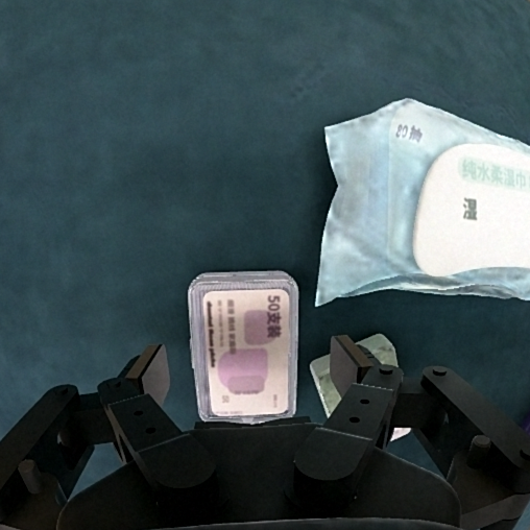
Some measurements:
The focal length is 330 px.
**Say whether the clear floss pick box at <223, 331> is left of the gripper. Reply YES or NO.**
YES.

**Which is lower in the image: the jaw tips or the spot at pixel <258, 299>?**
The jaw tips.

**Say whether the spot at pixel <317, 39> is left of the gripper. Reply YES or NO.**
NO.

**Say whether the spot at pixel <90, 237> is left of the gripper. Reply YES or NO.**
YES.

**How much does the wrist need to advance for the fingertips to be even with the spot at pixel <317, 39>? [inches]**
1.8 in.

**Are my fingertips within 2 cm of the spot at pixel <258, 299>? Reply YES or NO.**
NO.

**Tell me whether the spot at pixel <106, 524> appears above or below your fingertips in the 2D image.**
Below.

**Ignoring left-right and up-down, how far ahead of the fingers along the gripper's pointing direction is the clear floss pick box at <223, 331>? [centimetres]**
2.2 cm.

